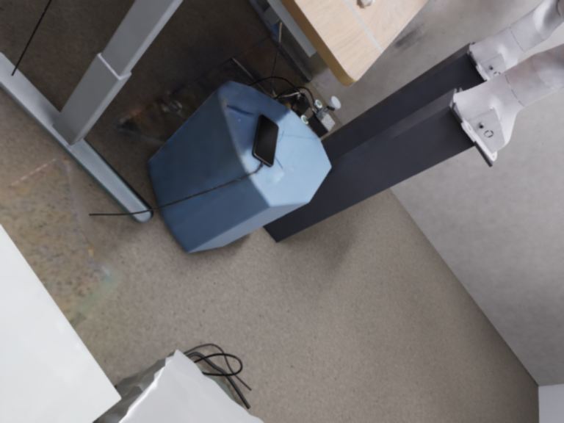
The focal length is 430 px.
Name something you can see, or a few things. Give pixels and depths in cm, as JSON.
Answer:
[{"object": "black phone", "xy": [263, 139], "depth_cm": 126.0}]

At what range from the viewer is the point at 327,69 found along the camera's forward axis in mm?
2390

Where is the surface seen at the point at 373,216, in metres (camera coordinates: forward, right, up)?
(2.380, 0.503, -0.026)

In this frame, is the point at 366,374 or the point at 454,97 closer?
the point at 454,97

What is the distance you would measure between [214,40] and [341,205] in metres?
1.053

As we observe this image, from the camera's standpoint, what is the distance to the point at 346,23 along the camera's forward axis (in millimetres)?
923

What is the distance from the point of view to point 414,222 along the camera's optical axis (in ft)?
8.790

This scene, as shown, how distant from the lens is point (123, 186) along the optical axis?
1372mm

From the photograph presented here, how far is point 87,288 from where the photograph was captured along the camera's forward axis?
1.213m

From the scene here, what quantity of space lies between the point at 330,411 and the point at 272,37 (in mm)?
1875

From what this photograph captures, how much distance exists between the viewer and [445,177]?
244.5 cm

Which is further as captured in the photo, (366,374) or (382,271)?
(382,271)

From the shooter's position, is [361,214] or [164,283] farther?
[361,214]

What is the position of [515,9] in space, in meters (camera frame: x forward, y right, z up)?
(1.894, 1.021, 0.883)

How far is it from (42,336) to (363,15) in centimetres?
97.4

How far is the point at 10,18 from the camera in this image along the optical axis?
1.362 metres

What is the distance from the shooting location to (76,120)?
4.009 feet

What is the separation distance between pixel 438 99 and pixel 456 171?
3.915 feet
